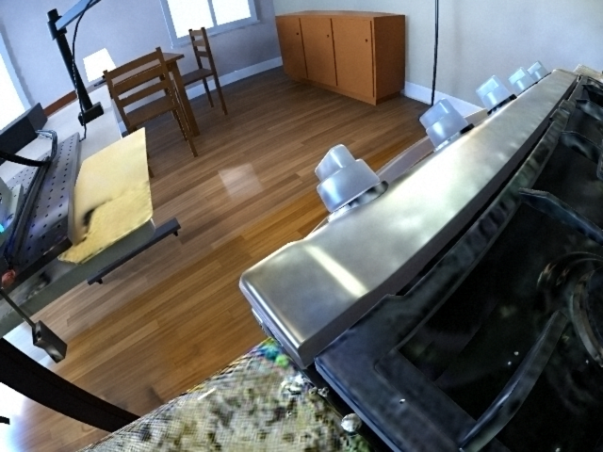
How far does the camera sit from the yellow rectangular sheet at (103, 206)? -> 286 mm.
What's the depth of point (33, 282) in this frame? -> 219 mm or so.
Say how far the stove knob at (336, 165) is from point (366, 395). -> Best guess: 138 mm.
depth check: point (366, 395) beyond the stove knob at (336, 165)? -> no
